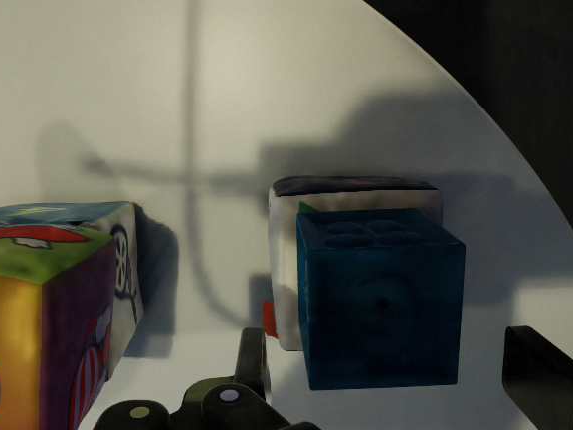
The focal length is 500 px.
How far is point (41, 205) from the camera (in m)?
0.285
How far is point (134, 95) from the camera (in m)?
0.291
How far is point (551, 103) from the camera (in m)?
1.014
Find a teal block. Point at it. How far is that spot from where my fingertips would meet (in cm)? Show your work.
Where the fingertips would meet: pixel (377, 341), depth ~ 16.5 cm
Teal block: pixel (412, 270), depth ~ 17.5 cm
Ahead = object depth - fingertip depth = 17.5 - 16.5 = 1.0 cm
Right of the fingertips ~ 1.4 cm
Down from the fingertips ~ -2.2 cm
Total distance = sqrt(ahead**2 + right**2 + down**2) = sqrt(1.0**2 + 1.4**2 + (-2.2)**2) = 2.8 cm
